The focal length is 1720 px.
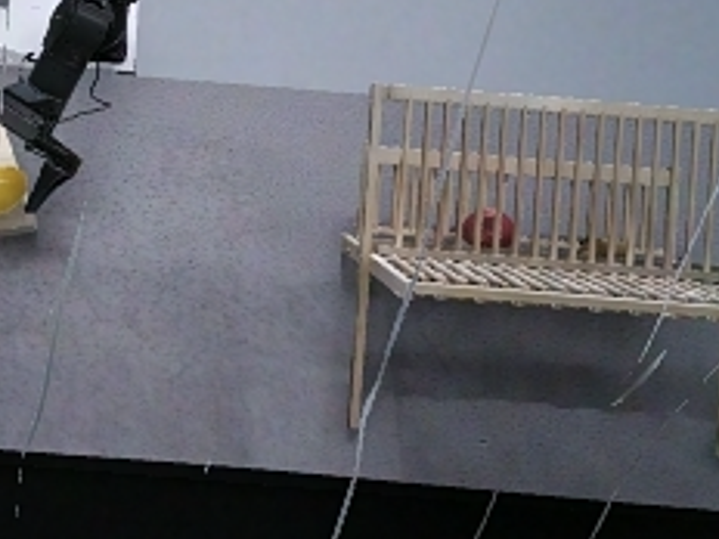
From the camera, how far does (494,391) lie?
2.109 meters

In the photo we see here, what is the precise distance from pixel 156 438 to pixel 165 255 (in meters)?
0.276

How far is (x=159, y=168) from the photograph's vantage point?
224.0 centimetres

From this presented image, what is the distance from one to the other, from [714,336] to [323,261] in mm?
483

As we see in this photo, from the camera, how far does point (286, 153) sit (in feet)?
7.551

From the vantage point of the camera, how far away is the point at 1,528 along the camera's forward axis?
206.1 cm

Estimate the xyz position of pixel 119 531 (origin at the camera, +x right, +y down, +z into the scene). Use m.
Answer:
(-0.288, 0.316, 2.077)

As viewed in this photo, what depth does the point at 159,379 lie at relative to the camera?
6.631 ft

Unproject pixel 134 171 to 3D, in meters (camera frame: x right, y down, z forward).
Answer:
(-0.290, -0.126, 2.228)

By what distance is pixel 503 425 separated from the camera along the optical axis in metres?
2.079

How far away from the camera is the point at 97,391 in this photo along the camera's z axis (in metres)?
1.992

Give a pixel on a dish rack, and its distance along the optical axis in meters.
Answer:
(516, 261), 2.053 meters

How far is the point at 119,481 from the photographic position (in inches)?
78.57

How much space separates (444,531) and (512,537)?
0.081 metres
